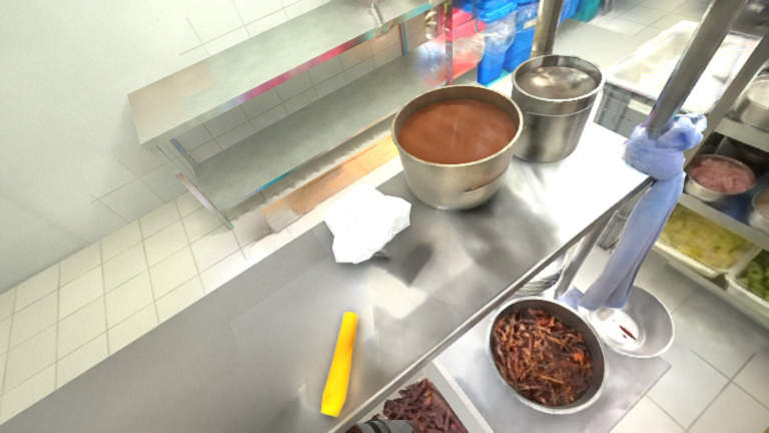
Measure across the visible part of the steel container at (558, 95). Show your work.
Real size ≈ 15.7 cm
Endpoints: (558, 54), (558, 161)
Size in pixels = 161 - 54 = 107 px
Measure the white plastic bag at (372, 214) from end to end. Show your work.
Real size ≈ 11.3 cm
Endpoints: (332, 247), (394, 196)
Size in pixels = √((394 - 332)² + (247 - 196)²) = 80 px
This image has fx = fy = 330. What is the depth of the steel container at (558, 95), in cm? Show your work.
Depth = focal length · real size / size in pixels = 330 · 15.7 / 107 = 48.4 cm
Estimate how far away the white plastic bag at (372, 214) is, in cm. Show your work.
Depth = focal length · real size / size in pixels = 330 · 11.3 / 80 = 46.6 cm
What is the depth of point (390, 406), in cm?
70.5
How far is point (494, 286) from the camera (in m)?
0.41
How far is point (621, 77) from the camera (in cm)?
123.5
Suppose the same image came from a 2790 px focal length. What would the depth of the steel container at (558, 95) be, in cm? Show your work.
Depth = focal length · real size / size in pixels = 2790 · 15.7 / 107 = 409.4 cm
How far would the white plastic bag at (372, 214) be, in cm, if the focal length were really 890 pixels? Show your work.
Depth = focal length · real size / size in pixels = 890 · 11.3 / 80 = 125.7 cm
